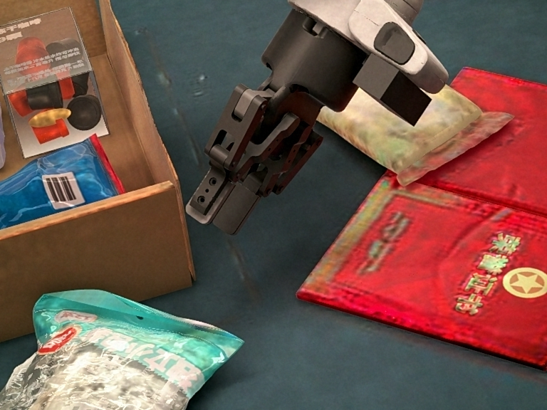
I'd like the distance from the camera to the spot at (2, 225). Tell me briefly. Depth: 1.34 metres.
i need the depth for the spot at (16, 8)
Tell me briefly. I'd say 1.53 metres.
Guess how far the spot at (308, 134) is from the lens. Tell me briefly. Somewhere near 1.23 metres.
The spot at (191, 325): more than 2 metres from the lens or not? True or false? false
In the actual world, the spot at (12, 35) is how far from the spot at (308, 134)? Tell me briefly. approx 0.39 metres
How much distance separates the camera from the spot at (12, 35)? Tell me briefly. 1.50 metres.
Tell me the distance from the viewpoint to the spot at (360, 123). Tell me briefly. Roughly 1.41 metres from the viewpoint.
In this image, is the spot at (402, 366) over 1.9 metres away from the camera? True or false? false
